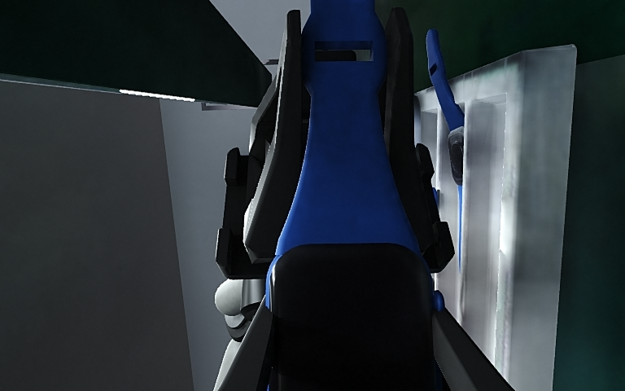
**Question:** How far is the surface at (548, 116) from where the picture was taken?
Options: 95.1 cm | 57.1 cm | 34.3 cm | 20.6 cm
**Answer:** 20.6 cm

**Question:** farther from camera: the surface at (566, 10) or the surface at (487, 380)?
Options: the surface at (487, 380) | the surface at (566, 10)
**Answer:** the surface at (566, 10)

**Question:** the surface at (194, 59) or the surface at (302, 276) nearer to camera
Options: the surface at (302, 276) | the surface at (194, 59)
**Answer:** the surface at (302, 276)

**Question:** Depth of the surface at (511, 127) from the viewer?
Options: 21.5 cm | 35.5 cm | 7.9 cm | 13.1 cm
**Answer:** 21.5 cm

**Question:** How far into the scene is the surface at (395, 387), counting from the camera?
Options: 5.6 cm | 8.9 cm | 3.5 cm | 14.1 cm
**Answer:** 8.9 cm

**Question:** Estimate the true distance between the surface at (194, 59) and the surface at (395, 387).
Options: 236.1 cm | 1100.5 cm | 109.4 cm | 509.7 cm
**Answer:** 109.4 cm

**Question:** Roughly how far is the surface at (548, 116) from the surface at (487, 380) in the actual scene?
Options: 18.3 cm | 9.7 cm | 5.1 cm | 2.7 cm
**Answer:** 18.3 cm

